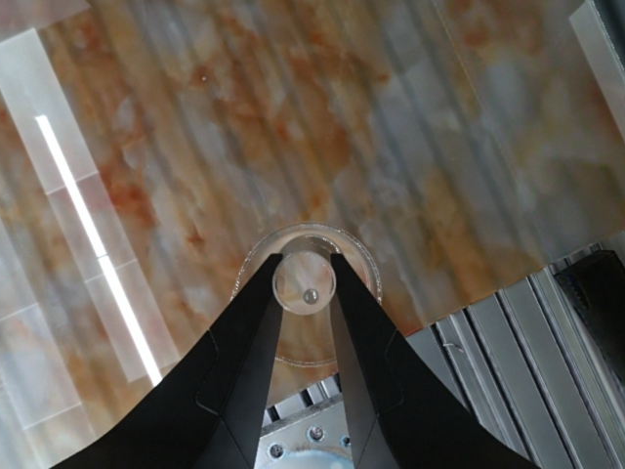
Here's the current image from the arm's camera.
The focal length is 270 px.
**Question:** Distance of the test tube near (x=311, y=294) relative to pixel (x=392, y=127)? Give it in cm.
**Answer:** 20.1 cm.

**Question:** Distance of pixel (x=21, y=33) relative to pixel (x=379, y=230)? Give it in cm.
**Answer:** 44.9 cm.

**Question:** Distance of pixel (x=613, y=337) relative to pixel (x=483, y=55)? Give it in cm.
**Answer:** 32.5 cm.

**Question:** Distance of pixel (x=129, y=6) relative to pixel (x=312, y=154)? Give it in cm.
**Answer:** 25.9 cm.

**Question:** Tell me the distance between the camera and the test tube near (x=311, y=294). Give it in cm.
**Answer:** 23.7 cm.

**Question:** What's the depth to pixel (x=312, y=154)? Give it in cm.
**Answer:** 29.4 cm.

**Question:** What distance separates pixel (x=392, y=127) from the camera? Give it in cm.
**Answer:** 29.4 cm.

